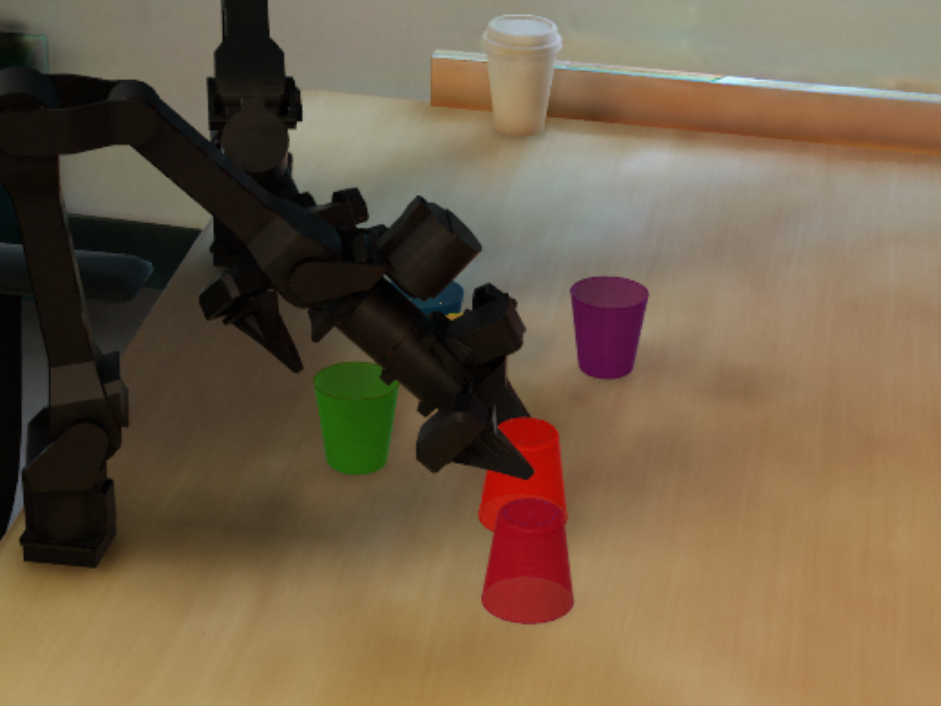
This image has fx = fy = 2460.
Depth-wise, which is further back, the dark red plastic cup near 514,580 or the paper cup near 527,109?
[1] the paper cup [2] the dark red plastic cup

[1] the paper cup

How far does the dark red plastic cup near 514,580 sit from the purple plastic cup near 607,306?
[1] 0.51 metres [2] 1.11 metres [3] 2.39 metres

[1] 0.51 metres

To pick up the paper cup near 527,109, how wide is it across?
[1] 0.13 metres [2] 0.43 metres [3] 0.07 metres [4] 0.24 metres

[3] 0.07 metres

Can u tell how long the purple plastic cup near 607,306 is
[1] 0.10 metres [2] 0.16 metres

[1] 0.10 metres

